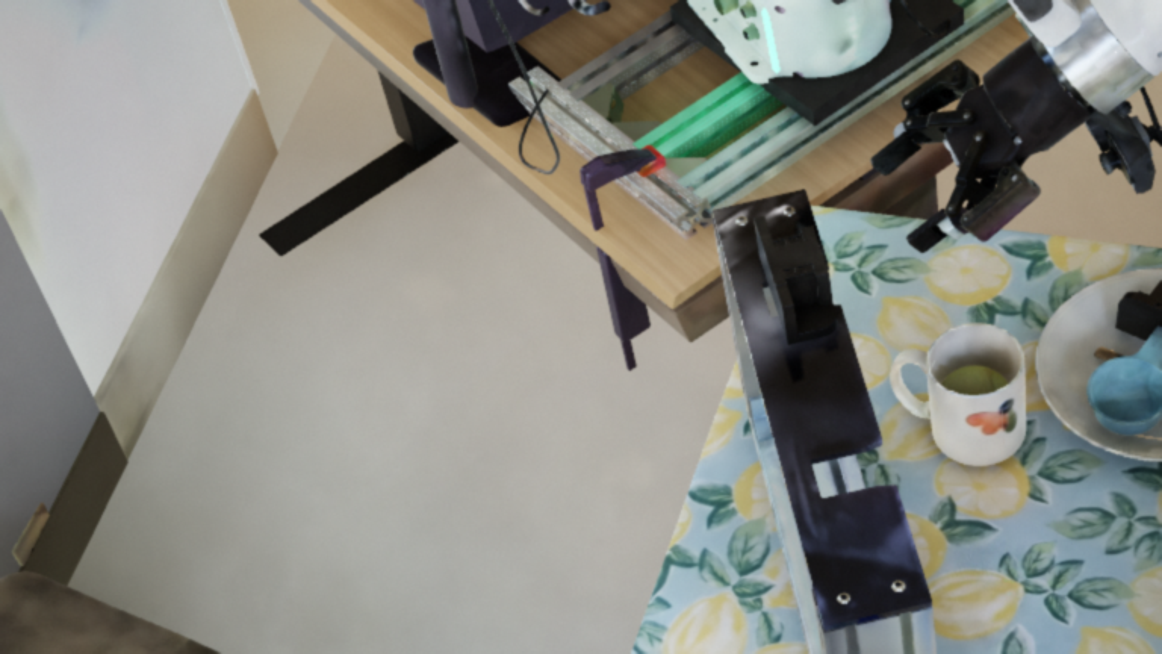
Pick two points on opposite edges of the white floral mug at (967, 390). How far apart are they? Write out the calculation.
Actual size ≈ 12.3 cm
Edges: (941, 334), (1000, 461)
Apparent size = √((1000 − 941)² + (461 − 334)²) = 140 px
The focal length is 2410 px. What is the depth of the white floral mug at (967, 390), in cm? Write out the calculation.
Depth = focal length × actual size ÷ apparent size = 2410 × 12.3 ÷ 140 = 211.7 cm
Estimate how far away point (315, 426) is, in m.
3.25
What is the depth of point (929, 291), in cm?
223.3
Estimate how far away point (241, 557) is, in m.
3.12
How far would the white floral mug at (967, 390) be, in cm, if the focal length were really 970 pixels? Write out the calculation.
Depth = focal length × actual size ÷ apparent size = 970 × 12.3 ÷ 140 = 85.2 cm
